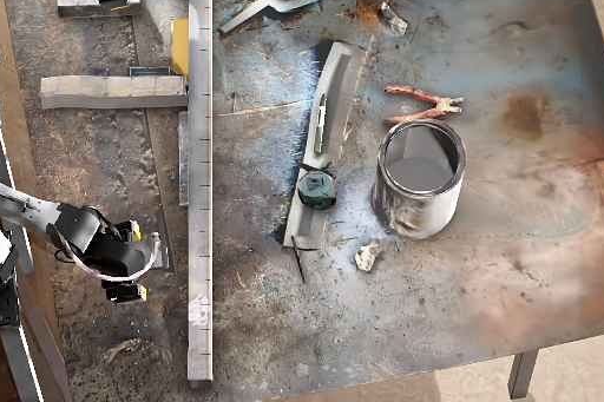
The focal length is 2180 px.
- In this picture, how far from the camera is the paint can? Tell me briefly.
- Maybe 15 feet.
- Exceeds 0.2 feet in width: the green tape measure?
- Yes
